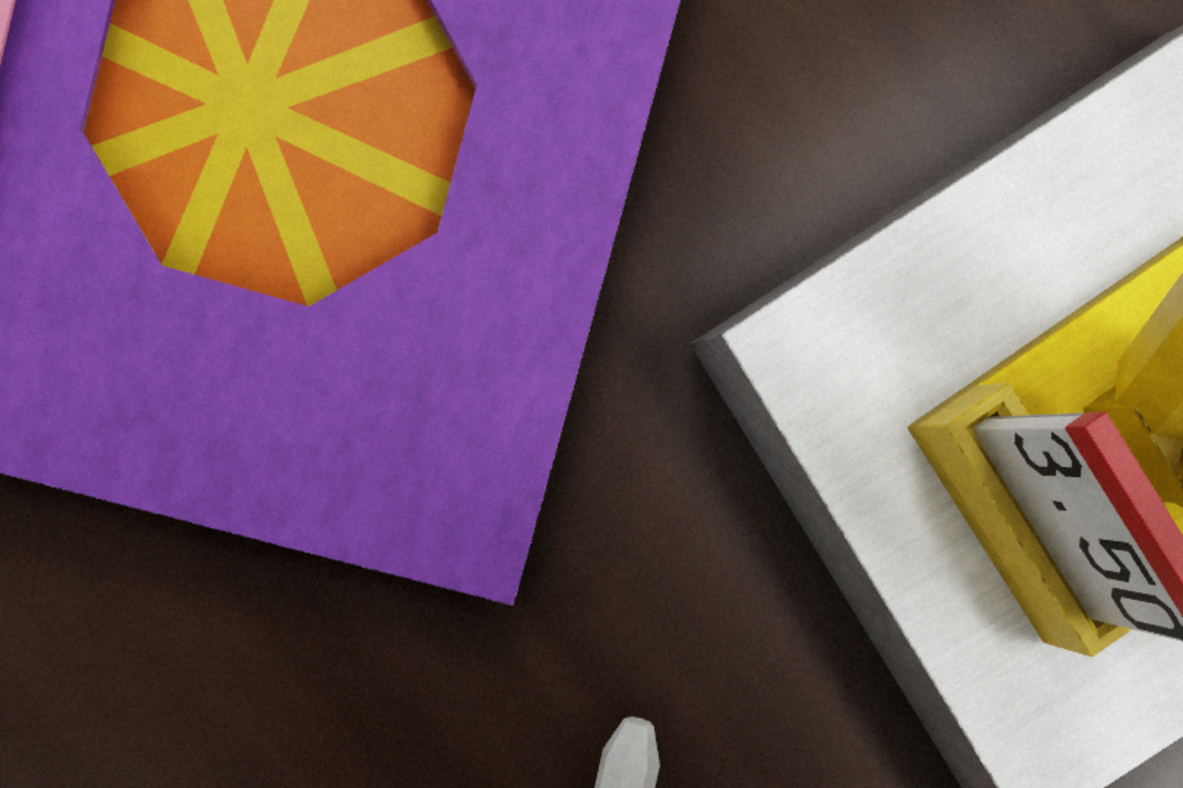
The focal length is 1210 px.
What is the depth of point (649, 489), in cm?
23.7
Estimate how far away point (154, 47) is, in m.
0.212
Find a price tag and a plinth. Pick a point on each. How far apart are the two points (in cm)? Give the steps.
Price tag: pixel (1096, 555), depth ≈ 19.2 cm
Plinth: pixel (958, 244), depth ≈ 21.4 cm
Gap in the image plane ≈ 5.6 cm
Depth gap = 21.4 − 19.2 = 2.2 cm
Total distance = √(gap in the image plane² + depth gap²) = √(5.6² + 2.2²) = 6.0 cm
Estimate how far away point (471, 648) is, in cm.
23.8
